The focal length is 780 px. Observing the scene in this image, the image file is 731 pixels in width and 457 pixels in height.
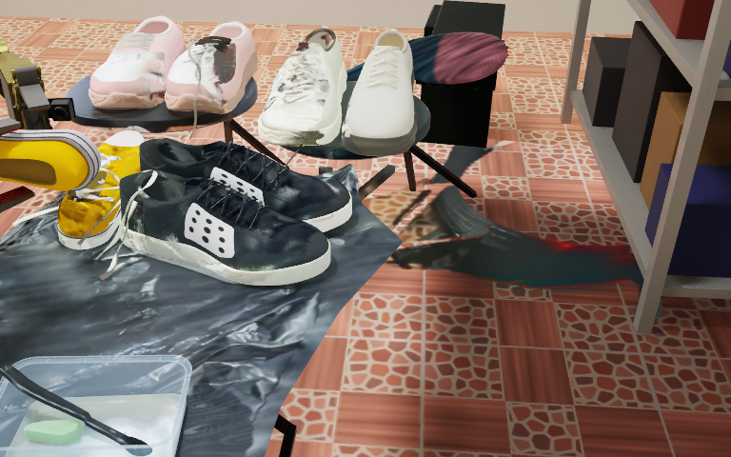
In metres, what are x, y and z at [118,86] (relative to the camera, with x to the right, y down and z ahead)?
(-0.423, -0.243, 1.340)

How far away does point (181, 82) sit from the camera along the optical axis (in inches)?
51.96

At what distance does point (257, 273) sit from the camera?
1042mm

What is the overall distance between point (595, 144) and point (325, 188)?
1145 mm

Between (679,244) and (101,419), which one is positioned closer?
(101,419)

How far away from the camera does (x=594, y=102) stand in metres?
2.15

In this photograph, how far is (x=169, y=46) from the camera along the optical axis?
1496mm

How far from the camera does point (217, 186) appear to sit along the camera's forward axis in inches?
42.79

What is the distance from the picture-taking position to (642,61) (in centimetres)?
186.1

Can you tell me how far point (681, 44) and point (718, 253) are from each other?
414 millimetres

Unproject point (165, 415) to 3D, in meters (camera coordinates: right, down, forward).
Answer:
(-0.217, 0.202, 0.847)

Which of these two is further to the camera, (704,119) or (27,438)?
(704,119)

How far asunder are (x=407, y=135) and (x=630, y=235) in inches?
27.91

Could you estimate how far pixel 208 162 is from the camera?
1137 mm

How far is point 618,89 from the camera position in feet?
6.88

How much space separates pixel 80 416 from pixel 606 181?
145.9 cm

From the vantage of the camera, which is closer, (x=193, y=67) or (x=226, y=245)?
(x=226, y=245)
